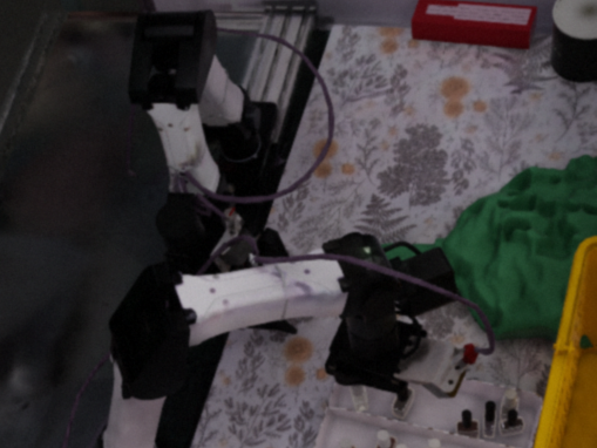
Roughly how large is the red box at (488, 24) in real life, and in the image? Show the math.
Actual size: about 18.8 cm
Edges: (411, 18), (534, 28)
Size in pixels = sqrt((534 - 411)^2 + (28 - 18)^2) = 123 px
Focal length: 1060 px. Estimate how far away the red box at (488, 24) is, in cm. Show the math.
Depth = focal length * actual size / size in pixels = 1060 * 18.8 / 123 = 162.0 cm
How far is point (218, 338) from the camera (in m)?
1.576
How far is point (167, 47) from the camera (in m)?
1.343
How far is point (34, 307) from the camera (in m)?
1.695
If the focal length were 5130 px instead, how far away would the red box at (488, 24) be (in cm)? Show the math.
Depth = focal length * actual size / size in pixels = 5130 * 18.8 / 123 = 784.1 cm
